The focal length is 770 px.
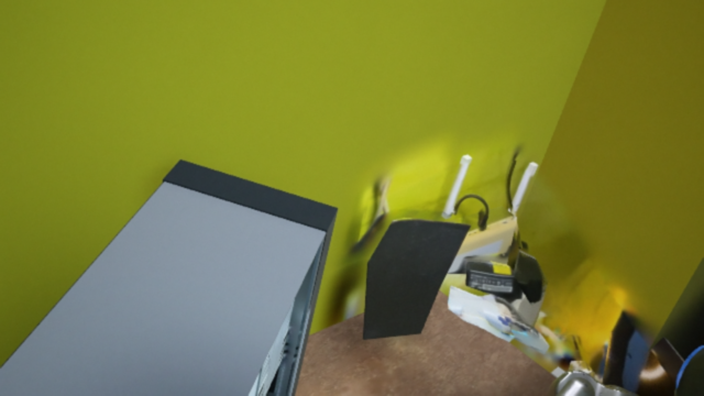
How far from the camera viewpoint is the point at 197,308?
638mm

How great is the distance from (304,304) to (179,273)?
7.03 inches

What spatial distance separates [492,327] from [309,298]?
0.465m

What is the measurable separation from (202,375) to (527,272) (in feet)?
2.670

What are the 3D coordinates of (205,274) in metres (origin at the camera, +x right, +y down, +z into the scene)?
(-0.128, 0.066, 0.673)

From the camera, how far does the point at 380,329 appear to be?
1.167 metres

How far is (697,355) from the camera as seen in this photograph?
0.589 m

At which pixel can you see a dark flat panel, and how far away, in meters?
(400,287), 1.171 meters

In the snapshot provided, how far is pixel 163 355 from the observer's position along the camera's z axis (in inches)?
23.22

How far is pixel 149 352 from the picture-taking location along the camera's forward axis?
59.0 cm

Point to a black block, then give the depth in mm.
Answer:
[505,282], 1272 mm

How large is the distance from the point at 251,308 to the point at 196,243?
94 millimetres

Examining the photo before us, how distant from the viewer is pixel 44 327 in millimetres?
590

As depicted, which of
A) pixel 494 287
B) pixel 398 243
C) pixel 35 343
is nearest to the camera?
pixel 35 343

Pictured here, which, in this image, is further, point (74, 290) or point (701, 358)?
point (74, 290)

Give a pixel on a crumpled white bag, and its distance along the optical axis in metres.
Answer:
[490,320], 1.187 metres

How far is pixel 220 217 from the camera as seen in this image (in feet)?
2.436

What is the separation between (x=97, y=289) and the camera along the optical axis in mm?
633

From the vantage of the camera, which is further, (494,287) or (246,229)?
(494,287)

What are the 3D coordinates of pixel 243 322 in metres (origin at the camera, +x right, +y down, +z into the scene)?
(-0.089, 0.102, 0.635)
